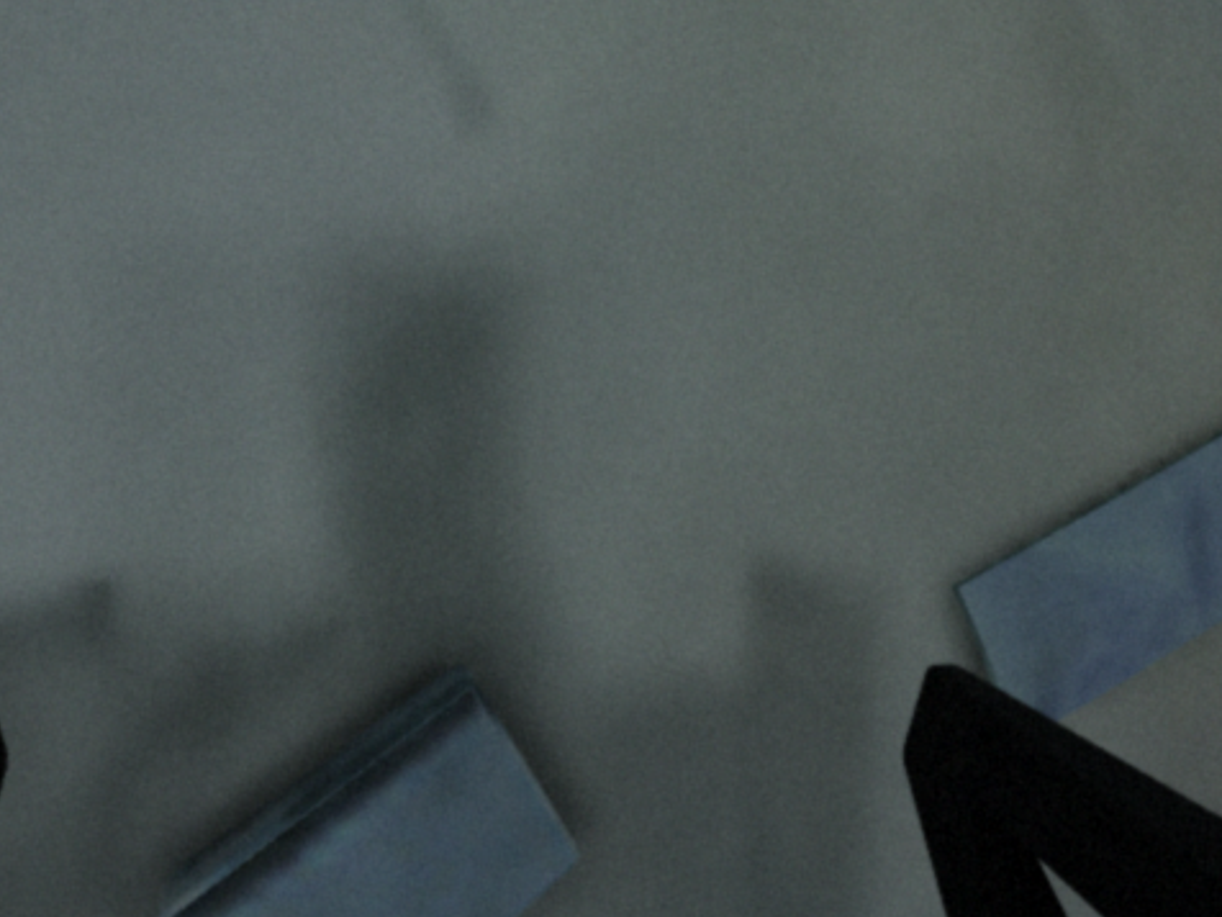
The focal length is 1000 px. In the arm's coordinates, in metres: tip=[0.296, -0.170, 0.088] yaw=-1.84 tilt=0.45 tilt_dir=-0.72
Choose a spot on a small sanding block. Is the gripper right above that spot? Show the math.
Small sanding block: pixel (293, 910)
Spot straight below the gripper: (393, 581)
Gap right in the picture ≈ -0.017 m
Gap up in the picture ≈ -0.047 m
Picture right, in the arm's axes = (cos(yaw), sin(yaw)) = (cos(-1.84), sin(-1.84)) = (-0.266, -0.964)
Picture up, in the arm's axes = (-sin(yaw), cos(yaw)) = (0.964, -0.266)
Move = gap right * picture right + gap up * picture up = -0.017 * (-0.266, -0.964) + (-0.047) * (0.964, -0.266) = (-0.041, 0.029) m
New position = tip + move = (0.296, -0.170) + (-0.041, 0.029) = (0.255, -0.141) m
Distance to move = sqrt((-0.041)^2 + 0.029^2) = 0.050 m
Lined up (within 0.02 m)? 0.050 >= 0.02, so no
